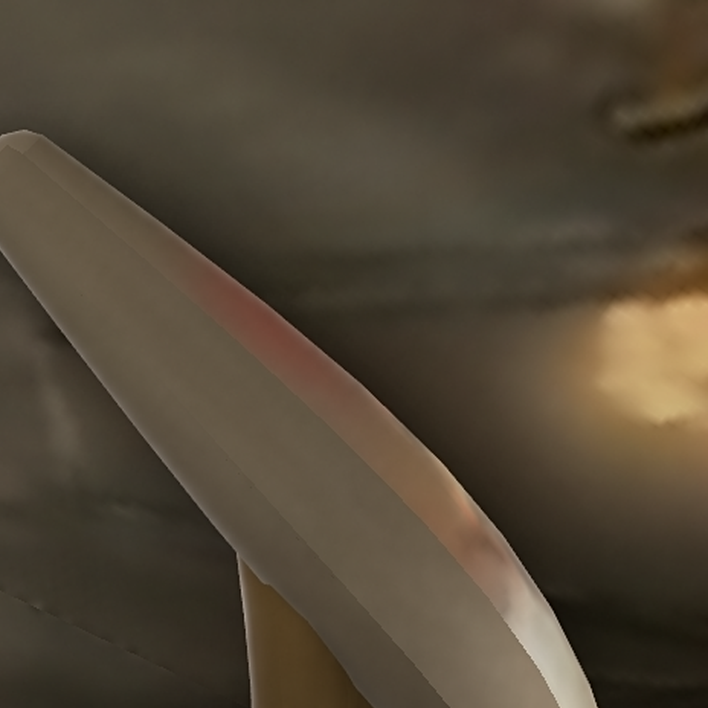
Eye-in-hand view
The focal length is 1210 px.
distance camera the olive-brown pliers at (218,373)
Answer:
Approximately 7.0 centimetres.
Is point (337,174) nearer than 10 centimetres to the camera or not? Yes or no?
Answer:
Yes.
Find the real distance, not the image one, between point (518,377) and the olive-brown pliers at (218,373).
Answer:
Approximately 2.8 centimetres.
the depth at point (22,247)?
Answer:
Approximately 6.9 centimetres.
